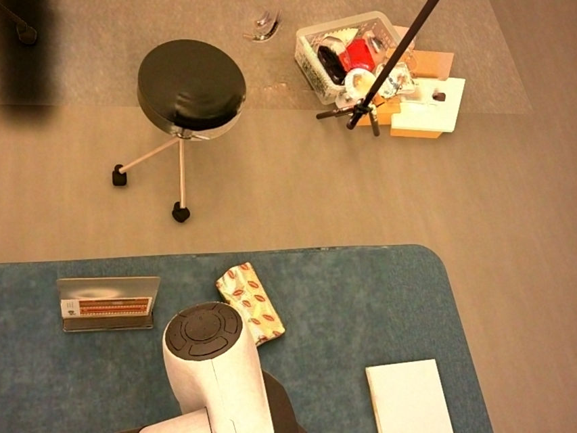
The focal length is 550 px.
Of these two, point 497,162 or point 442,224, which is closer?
point 442,224

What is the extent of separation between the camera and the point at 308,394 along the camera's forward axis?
0.992m

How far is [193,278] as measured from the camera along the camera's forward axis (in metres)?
1.015

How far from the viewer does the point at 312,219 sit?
2007 mm

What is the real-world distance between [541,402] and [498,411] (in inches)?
7.36

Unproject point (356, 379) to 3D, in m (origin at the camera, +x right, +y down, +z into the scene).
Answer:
(0.126, 0.301, 1.030)

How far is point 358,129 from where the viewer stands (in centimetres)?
224.1

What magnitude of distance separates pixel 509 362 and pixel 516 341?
0.089 m

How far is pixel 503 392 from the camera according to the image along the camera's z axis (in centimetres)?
195.0

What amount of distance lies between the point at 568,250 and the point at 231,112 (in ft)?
5.194

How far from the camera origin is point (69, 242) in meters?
1.714

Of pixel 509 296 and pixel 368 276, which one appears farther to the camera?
pixel 509 296

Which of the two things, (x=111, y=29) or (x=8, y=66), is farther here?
(x=111, y=29)

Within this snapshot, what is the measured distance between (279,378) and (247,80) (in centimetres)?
145.2

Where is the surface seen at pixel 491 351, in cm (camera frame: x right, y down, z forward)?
(72.4, 48.2, 200.3)

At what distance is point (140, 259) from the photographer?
39.38 inches

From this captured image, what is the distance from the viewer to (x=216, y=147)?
6.599 ft

